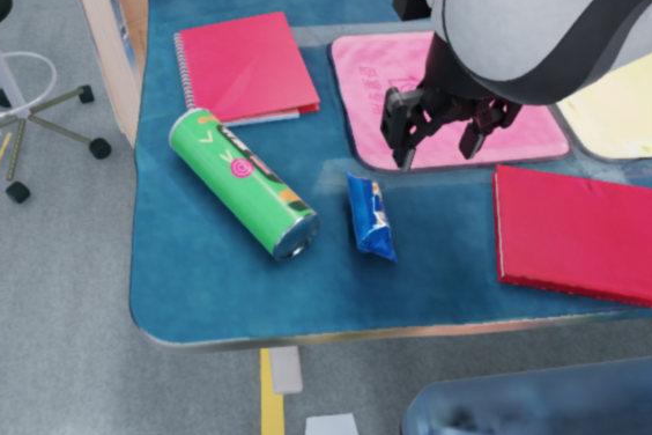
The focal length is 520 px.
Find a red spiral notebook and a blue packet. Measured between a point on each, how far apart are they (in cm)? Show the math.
Red spiral notebook: at (231, 79), depth ≈ 75.5 cm
Blue packet: at (373, 219), depth ≈ 56.4 cm
Difference in the image plane ≈ 25.2 cm
Depth difference = 75.5 - 56.4 = 19.1 cm
Total distance = √(difference in the image plane² + depth difference²) = √(25.2² + 19.1²) = 31.6 cm
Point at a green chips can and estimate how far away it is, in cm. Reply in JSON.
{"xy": [283, 230], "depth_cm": 53.7}
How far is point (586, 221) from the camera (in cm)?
59.7
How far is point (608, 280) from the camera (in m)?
0.551
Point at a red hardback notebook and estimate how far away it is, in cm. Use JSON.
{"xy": [583, 248], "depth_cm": 57.5}
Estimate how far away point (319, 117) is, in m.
0.727
